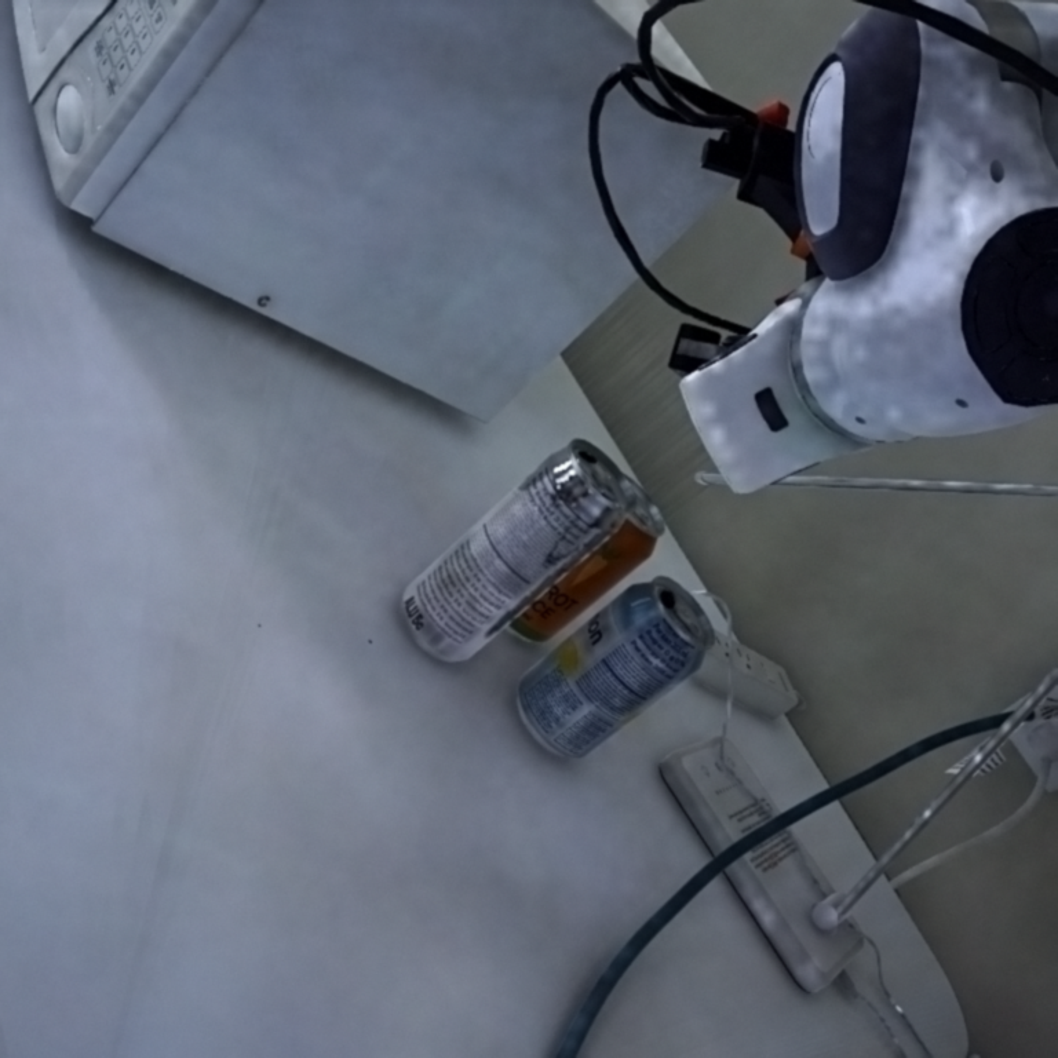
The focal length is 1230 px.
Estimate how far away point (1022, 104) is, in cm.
46.3
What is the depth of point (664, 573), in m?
1.110
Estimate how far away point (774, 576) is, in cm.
113.0
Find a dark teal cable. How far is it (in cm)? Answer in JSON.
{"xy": [790, 818], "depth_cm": 78.6}
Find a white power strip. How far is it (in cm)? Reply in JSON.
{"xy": [766, 697], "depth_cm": 103.9}
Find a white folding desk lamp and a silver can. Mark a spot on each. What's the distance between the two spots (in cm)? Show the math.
White folding desk lamp: at (784, 894), depth ≈ 83.7 cm
Silver can: at (467, 605), depth ≈ 72.2 cm
Gap in the image plane ≈ 29.2 cm
Depth gap = 83.7 - 72.2 = 11.5 cm
Total distance = √(gap in the image plane² + depth gap²) = √(29.2² + 11.5²) = 31.4 cm
